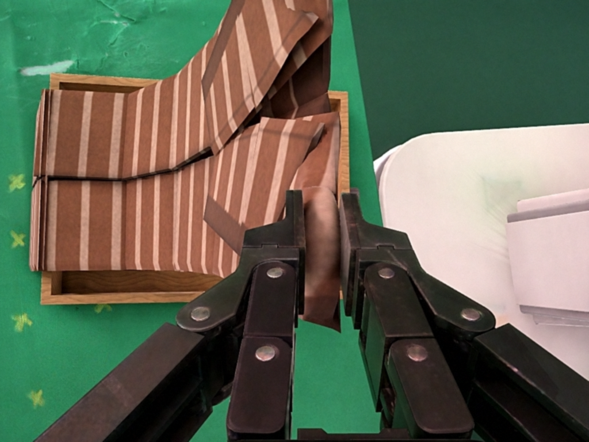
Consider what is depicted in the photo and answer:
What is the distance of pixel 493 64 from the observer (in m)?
1.362

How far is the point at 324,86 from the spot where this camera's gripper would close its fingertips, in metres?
0.071

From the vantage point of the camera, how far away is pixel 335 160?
184 mm

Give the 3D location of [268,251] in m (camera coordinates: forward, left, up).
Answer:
(0.128, 0.007, -0.008)

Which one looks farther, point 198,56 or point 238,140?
point 198,56

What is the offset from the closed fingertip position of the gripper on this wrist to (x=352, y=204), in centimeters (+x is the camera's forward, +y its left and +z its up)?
(-1.6, -1.0, 0.4)

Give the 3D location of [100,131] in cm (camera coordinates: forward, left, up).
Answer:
(42.6, 16.4, 7.6)

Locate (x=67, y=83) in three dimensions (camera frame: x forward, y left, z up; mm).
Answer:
(460, 208, 126)

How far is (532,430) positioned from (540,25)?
1.569 m

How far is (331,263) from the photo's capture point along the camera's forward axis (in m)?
0.155

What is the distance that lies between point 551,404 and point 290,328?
0.161 feet

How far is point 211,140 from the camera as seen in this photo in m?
0.298

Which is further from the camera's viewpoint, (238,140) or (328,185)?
(238,140)

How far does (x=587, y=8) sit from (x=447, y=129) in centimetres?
58.5

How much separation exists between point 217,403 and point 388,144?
1.217 metres

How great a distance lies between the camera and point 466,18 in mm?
1359

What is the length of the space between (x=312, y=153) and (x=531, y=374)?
122 mm

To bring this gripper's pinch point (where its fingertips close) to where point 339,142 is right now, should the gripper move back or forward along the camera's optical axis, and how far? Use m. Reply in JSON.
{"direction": "forward", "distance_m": 0.020}

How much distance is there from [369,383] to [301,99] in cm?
14.5

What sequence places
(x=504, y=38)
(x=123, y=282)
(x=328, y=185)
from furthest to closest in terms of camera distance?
(x=504, y=38), (x=123, y=282), (x=328, y=185)

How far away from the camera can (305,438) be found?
0.261 ft

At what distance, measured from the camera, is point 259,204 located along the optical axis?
0.229 meters

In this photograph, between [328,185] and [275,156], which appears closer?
[328,185]

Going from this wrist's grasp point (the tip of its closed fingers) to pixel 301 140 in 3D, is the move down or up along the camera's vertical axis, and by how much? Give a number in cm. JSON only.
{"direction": "up", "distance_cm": 3.2}

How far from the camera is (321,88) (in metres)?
0.215

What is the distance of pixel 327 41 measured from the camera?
20.9 cm

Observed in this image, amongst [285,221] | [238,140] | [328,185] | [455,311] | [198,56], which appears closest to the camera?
[455,311]
